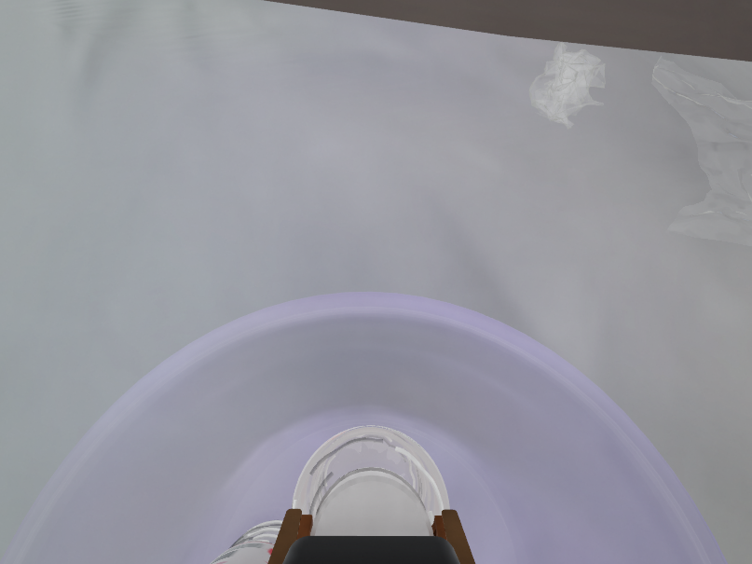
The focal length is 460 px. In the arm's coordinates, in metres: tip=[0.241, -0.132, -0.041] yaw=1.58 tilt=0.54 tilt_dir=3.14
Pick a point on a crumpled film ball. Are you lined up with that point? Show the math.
Crumpled film ball: at (564, 96)
Where the gripper would land: (371, 529)
Gap right in the picture ≈ 0.169 m
Gap up in the picture ≈ 0.290 m
Picture right, in the arm's axes = (cos(yaw), sin(yaw)) = (cos(1.58), sin(1.58)) = (-0.009, 1.000)
Picture up, in the arm's axes = (-sin(yaw), cos(yaw)) = (-1.000, -0.009)
Move = gap right × picture right + gap up × picture up = 0.169 × (-0.009, 1.000) + 0.290 × (-1.000, -0.009) = (-0.292, 0.166) m
Goal = tip + move = (0.241, -0.132) + (-0.292, 0.166) = (-0.051, 0.034) m
Length of the move = √((-0.292)² + 0.166²) = 0.336 m
Lined up (within 0.02 m)? 0.336 ≥ 0.02, so no
